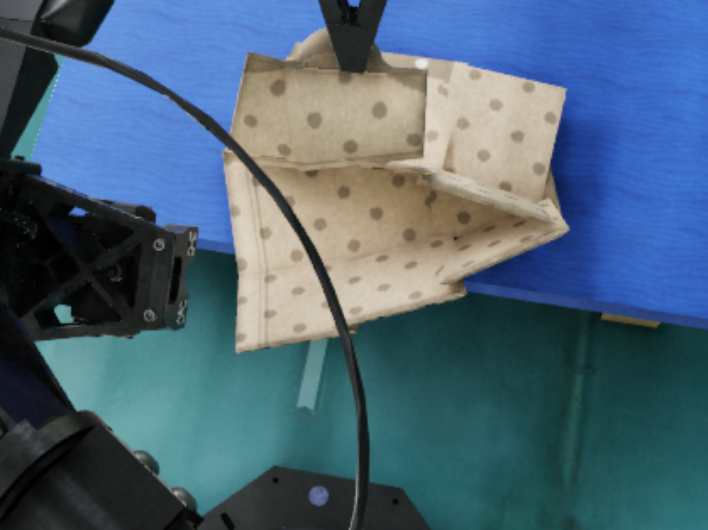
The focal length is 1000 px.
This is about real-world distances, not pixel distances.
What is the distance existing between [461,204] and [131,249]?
0.899ft

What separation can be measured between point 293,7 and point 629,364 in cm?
35.1

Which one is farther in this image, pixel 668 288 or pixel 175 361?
pixel 175 361

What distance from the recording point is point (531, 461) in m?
0.696

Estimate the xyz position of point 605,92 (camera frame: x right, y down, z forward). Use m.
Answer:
(0.172, -0.118, 0.690)

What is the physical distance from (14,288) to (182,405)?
1.093 feet

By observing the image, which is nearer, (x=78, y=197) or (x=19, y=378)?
(x=19, y=378)

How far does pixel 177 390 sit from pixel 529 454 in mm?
253

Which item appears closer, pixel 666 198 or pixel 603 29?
pixel 666 198

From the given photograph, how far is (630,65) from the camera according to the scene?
697mm

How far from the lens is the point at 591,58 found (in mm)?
700

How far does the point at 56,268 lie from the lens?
0.414 meters

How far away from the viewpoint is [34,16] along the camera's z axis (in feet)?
1.173

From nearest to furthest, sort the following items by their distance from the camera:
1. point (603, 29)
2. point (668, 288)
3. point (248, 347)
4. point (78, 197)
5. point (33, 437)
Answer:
point (33, 437)
point (78, 197)
point (248, 347)
point (668, 288)
point (603, 29)

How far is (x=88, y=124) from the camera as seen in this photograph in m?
0.699

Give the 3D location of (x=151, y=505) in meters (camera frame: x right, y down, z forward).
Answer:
(-0.053, 0.063, 0.262)

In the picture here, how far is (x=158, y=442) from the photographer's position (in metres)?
0.711

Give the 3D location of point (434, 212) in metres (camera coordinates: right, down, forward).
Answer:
(0.051, -0.034, 0.642)

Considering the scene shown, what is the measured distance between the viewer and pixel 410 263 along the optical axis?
0.619 meters

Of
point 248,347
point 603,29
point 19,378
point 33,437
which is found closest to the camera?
point 33,437

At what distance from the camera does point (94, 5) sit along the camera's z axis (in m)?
0.371

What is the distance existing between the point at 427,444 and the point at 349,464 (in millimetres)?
56

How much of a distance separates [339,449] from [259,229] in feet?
0.556
